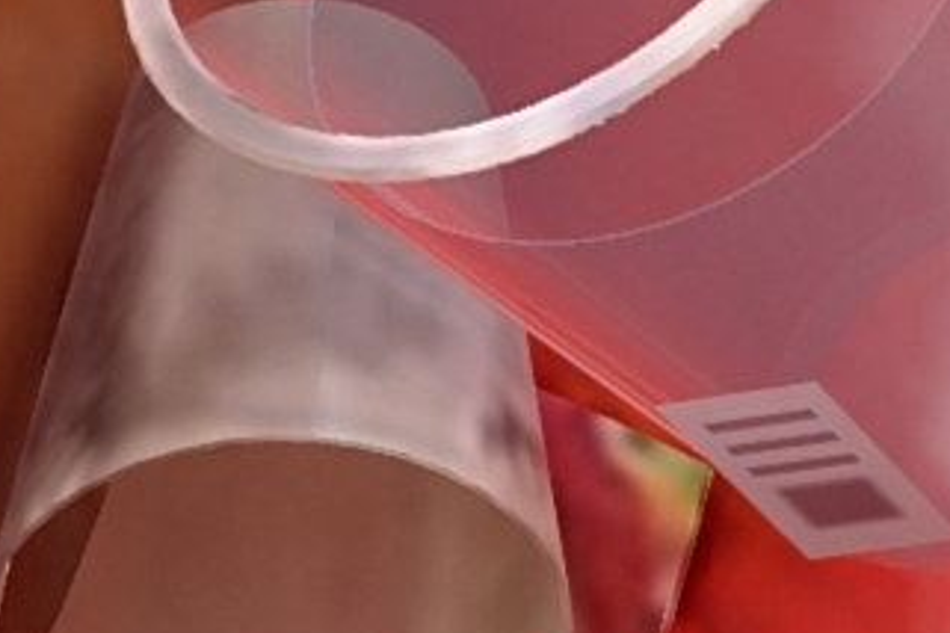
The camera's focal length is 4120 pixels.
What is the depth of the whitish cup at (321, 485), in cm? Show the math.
Physical span ≈ 6.6 cm
Opposite edges: (35, 402), (562, 555)
Apparent span = √((562 - 35)² + (555 - 402)²) = 549 px
Distance from the camera = focal length · physical span / apparent span = 4120 · 6.6 / 549 = 49.5 cm
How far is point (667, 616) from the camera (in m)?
0.507
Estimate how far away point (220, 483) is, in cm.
54.1
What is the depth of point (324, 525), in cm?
53.9
